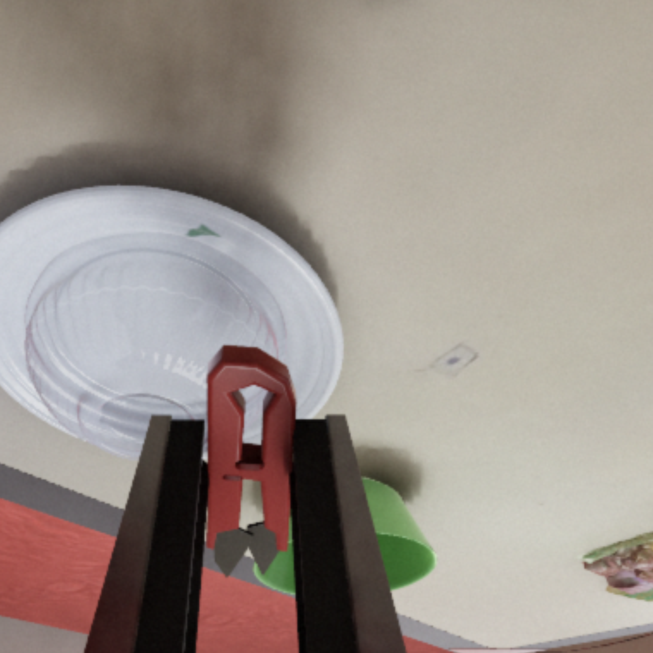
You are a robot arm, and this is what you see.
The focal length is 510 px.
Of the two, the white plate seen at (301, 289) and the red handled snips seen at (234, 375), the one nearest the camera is the red handled snips.
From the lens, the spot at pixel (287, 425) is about 10.8 centimeters away.
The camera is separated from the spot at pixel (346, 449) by 10.7 centimeters.
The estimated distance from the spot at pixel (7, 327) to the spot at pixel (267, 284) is 9.2 centimeters.
